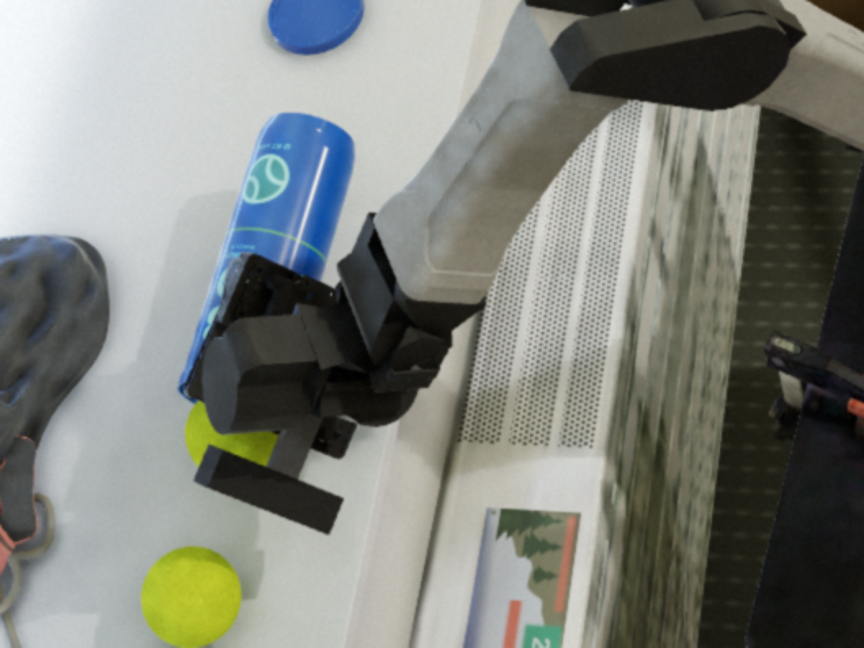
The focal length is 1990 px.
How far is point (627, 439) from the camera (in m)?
1.597
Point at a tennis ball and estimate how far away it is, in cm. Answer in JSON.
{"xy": [200, 578], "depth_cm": 128.1}
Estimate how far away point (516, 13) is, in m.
1.049
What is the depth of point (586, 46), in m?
0.997
